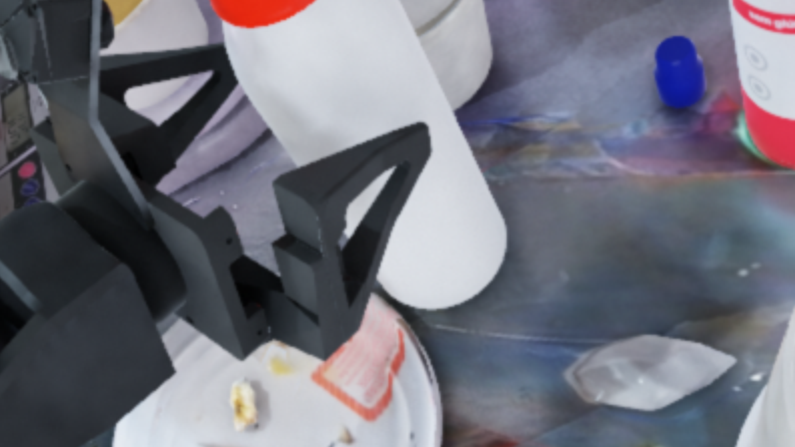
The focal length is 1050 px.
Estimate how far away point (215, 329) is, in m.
0.368
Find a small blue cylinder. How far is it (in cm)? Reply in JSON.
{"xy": [681, 61], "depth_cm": 47.6}
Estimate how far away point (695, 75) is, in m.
0.484
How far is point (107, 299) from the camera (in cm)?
32.4
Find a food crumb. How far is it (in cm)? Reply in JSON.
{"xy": [251, 415], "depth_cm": 50.1}
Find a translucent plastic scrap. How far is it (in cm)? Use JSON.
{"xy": [681, 369], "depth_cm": 43.1}
